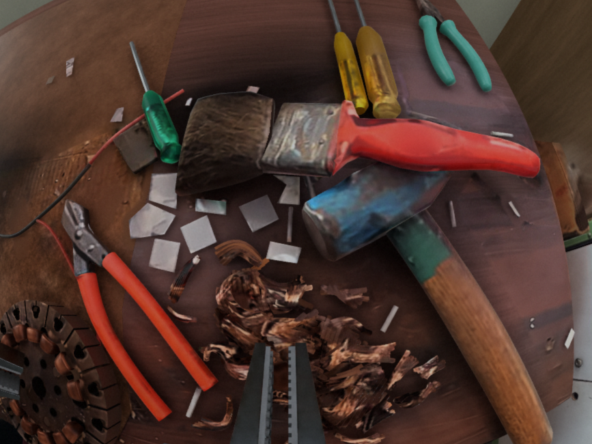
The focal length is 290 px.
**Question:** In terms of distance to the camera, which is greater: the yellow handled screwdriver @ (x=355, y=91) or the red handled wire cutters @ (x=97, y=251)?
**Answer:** yellow handled screwdriver

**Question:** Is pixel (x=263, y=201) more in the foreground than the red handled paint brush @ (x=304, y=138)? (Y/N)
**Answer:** N

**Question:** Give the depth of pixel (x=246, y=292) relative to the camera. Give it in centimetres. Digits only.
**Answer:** 16.8

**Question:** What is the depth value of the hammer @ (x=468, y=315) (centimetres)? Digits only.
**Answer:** 14.2

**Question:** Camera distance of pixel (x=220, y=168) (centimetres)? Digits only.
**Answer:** 16.8

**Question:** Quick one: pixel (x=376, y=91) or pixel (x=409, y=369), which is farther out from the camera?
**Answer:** pixel (x=376, y=91)

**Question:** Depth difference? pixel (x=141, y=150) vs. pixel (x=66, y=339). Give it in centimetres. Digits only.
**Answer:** 5.5

